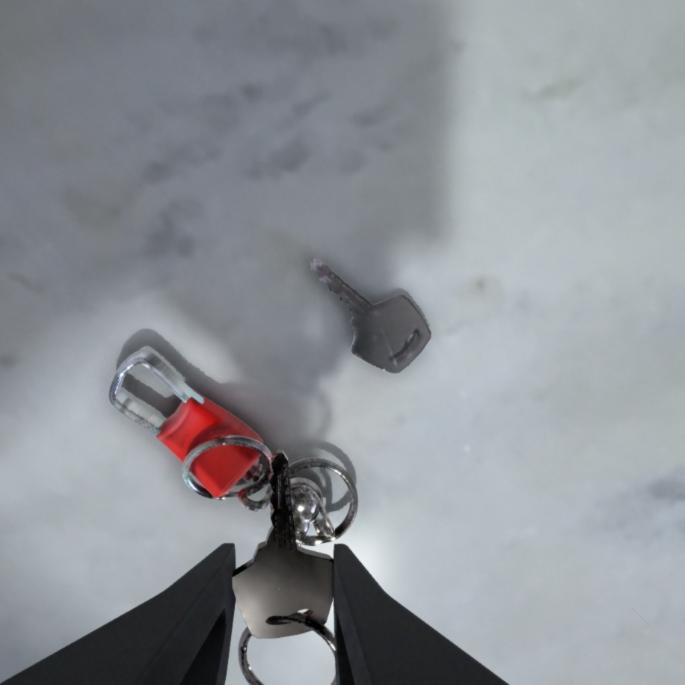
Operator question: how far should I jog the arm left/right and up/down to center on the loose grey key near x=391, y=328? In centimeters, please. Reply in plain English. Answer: Needs 3.1 cm to the right and 4.6 cm up to point at the loose grey key near x=391, y=328.
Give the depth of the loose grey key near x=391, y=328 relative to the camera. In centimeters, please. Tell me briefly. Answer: Looks like 17.1 cm.
